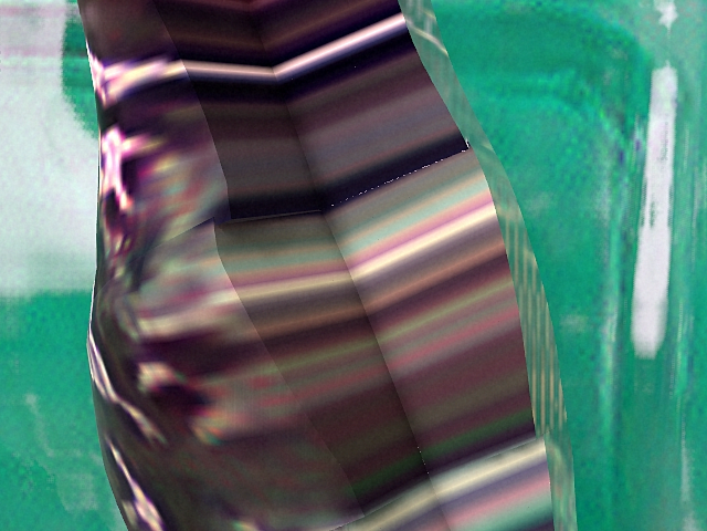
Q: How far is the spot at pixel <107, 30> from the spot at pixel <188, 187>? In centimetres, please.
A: 2.2 centimetres.
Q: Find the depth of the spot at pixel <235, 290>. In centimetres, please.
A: 9.4 centimetres.
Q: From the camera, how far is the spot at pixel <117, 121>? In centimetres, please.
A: 10.1 centimetres.
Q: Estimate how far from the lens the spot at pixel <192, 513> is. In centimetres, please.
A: 10.2 centimetres.
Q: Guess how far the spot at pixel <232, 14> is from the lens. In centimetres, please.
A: 11.4 centimetres.
